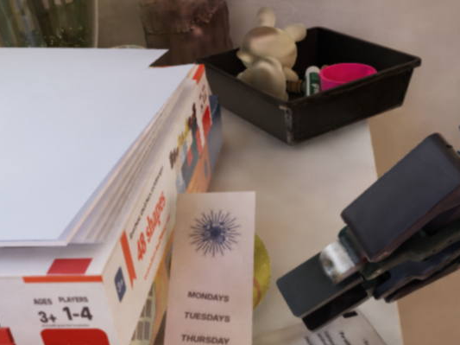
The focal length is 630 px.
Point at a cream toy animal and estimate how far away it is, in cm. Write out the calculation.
Location: (262, 41)
Edges: (243, 38), (294, 63)
Apparent size = sqrt((294 - 243)**2 + (63 - 38)**2) = 57 px
Actual size ~ 6.1 cm
Depth = focal length * actual size / apparent size = 630 * 6.1 / 57 = 67.4 cm
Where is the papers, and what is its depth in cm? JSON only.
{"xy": [61, 154], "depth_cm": 33.1}
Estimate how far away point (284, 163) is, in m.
0.566
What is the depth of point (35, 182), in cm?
30.5
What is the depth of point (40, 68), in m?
0.460
